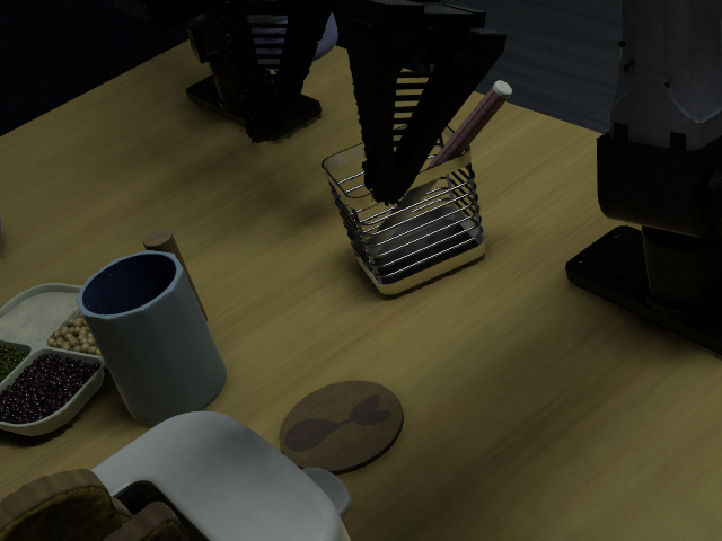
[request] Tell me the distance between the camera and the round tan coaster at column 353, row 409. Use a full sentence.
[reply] In camera coordinates, the round tan coaster at column 353, row 409 has a depth of 78.4 cm.
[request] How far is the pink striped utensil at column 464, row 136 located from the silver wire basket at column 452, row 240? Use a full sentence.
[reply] In the real scene, the pink striped utensil at column 464, row 136 and the silver wire basket at column 452, row 240 are separated by 12.3 cm, point to point.
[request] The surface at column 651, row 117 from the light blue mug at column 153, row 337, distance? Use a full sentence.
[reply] From the surface at column 651, row 117 to the light blue mug at column 153, row 337 it is 37.4 cm.
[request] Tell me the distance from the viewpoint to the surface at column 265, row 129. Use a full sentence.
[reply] The surface at column 265, row 129 sits 52.1 cm from the camera.
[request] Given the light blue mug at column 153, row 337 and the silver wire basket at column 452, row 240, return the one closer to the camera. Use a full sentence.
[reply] For the light blue mug at column 153, row 337 versus the silver wire basket at column 452, row 240, closer to the camera is the light blue mug.
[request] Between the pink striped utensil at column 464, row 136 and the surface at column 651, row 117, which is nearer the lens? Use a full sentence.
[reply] When the surface at column 651, row 117 and the pink striped utensil at column 464, row 136 are compared by distance to the camera, the closer is the surface at column 651, row 117.
